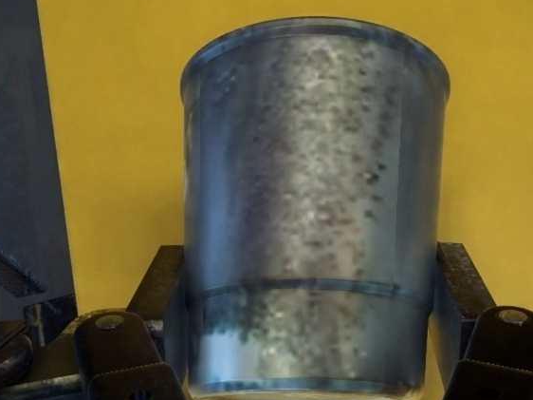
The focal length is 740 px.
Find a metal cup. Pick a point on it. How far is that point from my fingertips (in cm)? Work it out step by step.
Where the fingertips would meet: at (310, 278), depth ~ 17.3 cm
Metal cup: at (318, 294), depth ~ 13.5 cm
Ahead = object depth - fingertip depth = 13.5 - 17.3 = -3.8 cm
Right of the fingertips ~ 0.1 cm
Down from the fingertips ~ -0.4 cm
Straight-line distance = sqrt(ahead**2 + right**2 + down**2) = sqrt((-3.8)**2 + 0.1**2 + (-0.4)**2) = 3.8 cm
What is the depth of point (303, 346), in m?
0.132
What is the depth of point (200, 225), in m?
0.149
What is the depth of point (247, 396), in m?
0.162
